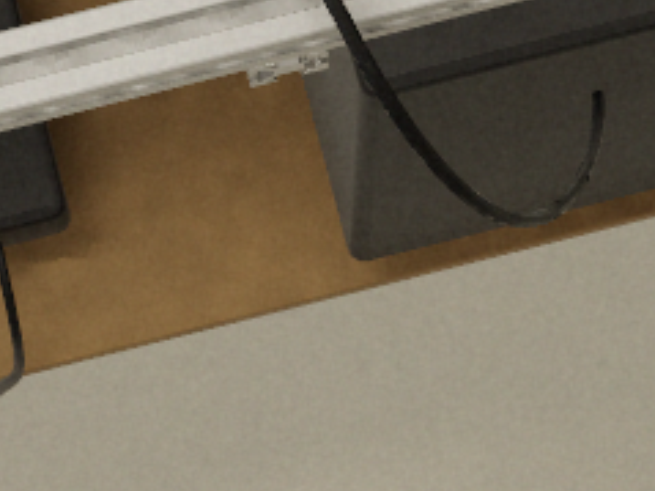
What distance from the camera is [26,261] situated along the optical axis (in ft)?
4.63

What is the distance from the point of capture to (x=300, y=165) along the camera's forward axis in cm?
141.8

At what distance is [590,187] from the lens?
4.500 ft

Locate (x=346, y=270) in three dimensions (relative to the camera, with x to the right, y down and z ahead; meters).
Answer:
(0.007, 0.009, 1.411)

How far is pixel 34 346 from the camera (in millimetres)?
1405

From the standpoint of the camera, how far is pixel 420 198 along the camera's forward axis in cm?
130.3

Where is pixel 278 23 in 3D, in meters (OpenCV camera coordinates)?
(-0.012, -0.053, 0.878)

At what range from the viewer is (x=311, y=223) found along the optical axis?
1.41 m

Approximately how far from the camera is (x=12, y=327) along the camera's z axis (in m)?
1.36

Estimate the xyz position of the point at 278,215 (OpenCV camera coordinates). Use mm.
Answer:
(-19, -12, 1414)

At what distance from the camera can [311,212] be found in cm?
141.5

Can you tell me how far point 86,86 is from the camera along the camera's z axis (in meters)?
0.88
